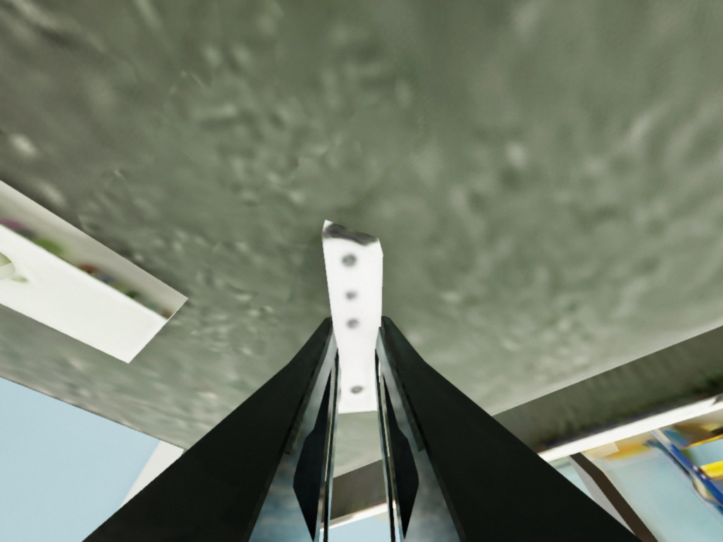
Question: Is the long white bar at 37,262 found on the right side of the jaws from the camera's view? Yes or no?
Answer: no

